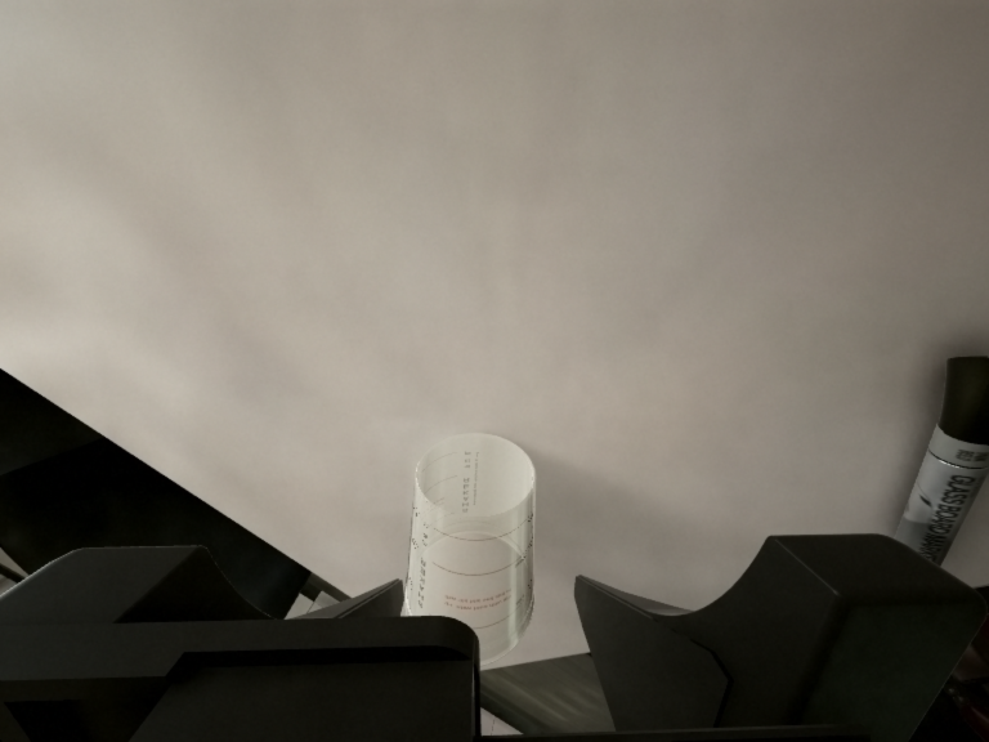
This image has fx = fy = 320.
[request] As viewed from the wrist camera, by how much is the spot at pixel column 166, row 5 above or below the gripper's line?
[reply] The spot at pixel column 166, row 5 is 24.1 cm up.
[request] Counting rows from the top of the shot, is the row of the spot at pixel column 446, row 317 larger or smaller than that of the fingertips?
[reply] The row number is smaller for the spot at pixel column 446, row 317.
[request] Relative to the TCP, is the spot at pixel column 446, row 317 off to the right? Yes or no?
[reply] no
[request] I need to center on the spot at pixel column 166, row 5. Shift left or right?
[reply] The answer is left.
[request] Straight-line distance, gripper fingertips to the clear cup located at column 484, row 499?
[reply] I'd put it at 3.7 cm.
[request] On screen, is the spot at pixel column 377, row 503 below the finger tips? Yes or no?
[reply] No.
